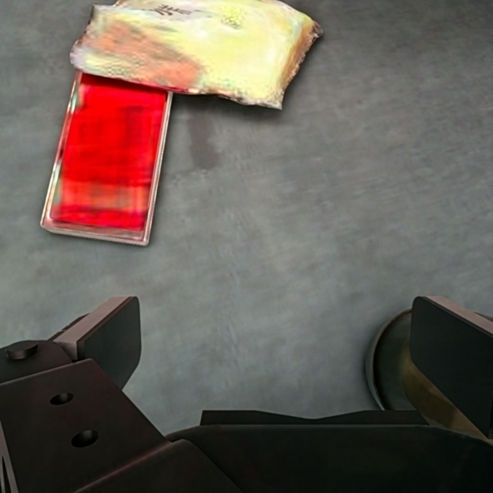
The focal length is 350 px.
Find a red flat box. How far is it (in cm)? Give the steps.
Position in the image: (113, 114)
Opposite edges: (58, 149), (159, 172)
Apparent size = √((159 - 58)² + (172 - 149)²) = 104 px
True size ≈ 7.6 cm
Depth = focal length × true size / apparent size = 350 × 7.6 / 104 = 25.6 cm
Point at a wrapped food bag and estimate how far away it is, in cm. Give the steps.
Position in the image: (213, 59)
Opposite edges: (88, 22), (303, 59)
Apparent size = √((303 - 88)² + (59 - 22)²) = 218 px
True size ≈ 16.8 cm
Depth = focal length × true size / apparent size = 350 × 16.8 / 218 = 27.0 cm
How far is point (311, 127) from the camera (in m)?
0.28
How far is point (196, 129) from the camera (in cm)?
27.9
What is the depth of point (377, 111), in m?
0.29
